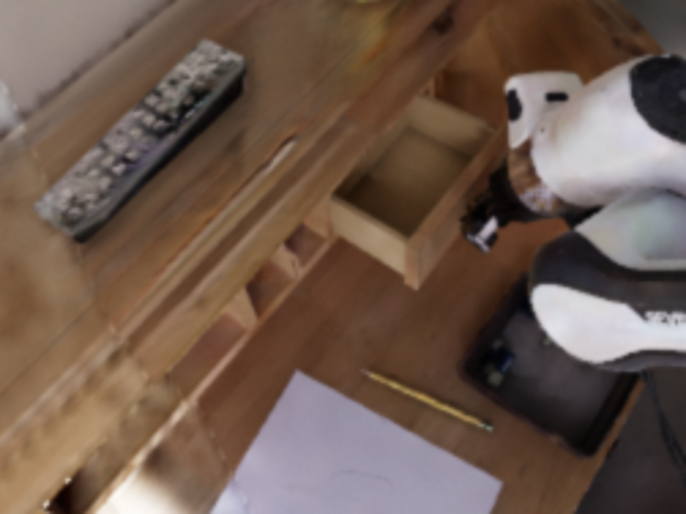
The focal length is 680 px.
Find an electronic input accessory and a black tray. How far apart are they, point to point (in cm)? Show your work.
Electronic input accessory: at (203, 66), depth ≈ 61.3 cm
Black tray: at (558, 392), depth ≈ 83.1 cm
Difference across the image ≈ 54.4 cm
Depth difference = 83.1 - 61.3 = 21.8 cm
Total distance = √(difference across the image² + depth difference²) = √(54.4² + 21.8²) = 58.6 cm
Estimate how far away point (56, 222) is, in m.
0.543
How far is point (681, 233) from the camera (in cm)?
44.9
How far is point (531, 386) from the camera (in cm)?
84.0
